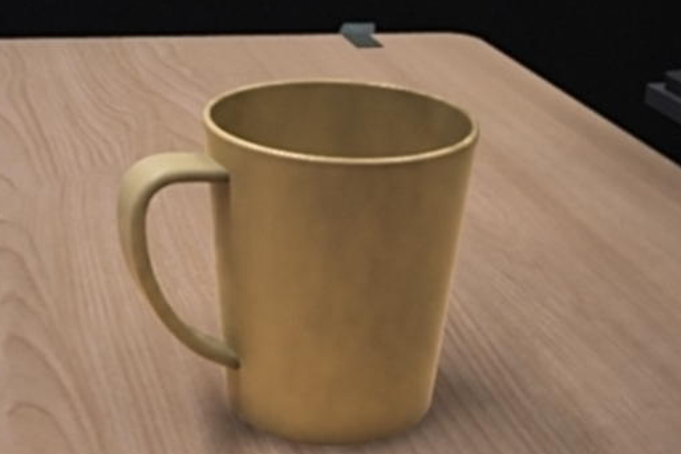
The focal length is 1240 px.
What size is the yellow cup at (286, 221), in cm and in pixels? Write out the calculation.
Real span ≈ 12.1 cm
Edge pixels: (250, 425), (313, 79)
Span in the image = √((313 − 250)² + (425 − 79)²) = 352 px
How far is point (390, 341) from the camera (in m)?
0.385
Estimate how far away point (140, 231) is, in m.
0.364
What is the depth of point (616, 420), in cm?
42.4
